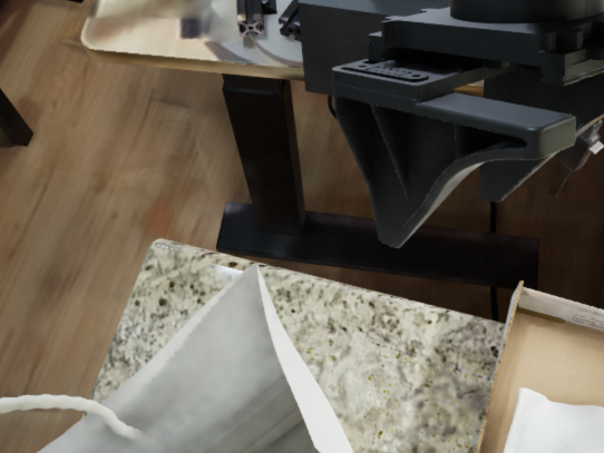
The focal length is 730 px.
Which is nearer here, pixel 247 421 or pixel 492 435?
pixel 247 421

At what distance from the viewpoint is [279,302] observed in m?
0.636

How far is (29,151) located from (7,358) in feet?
1.602

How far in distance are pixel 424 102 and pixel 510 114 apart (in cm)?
3.3

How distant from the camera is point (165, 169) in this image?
1679 millimetres

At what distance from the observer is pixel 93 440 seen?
0.952ft

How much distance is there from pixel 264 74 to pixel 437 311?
35.1 cm

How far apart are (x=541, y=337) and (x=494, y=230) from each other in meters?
0.980

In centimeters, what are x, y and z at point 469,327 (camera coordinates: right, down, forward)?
(14.2, 8.6, 61.7)

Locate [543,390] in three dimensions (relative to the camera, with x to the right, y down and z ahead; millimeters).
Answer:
(195, 132, 589)

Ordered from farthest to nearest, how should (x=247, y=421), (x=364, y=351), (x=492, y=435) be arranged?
(x=364, y=351)
(x=492, y=435)
(x=247, y=421)

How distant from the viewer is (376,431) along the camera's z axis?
587mm

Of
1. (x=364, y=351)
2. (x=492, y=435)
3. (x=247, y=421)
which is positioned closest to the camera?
(x=247, y=421)

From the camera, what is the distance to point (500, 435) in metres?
0.576

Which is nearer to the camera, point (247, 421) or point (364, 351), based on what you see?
point (247, 421)

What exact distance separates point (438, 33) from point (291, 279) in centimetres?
39.8

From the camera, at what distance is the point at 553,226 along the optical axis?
5.147 ft

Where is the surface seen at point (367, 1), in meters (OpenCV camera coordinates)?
(0.058, -0.199, 0.647)

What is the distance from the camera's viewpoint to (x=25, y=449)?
1442mm

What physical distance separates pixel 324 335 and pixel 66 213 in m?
1.168

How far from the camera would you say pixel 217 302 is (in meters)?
0.290

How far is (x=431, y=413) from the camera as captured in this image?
59.0cm
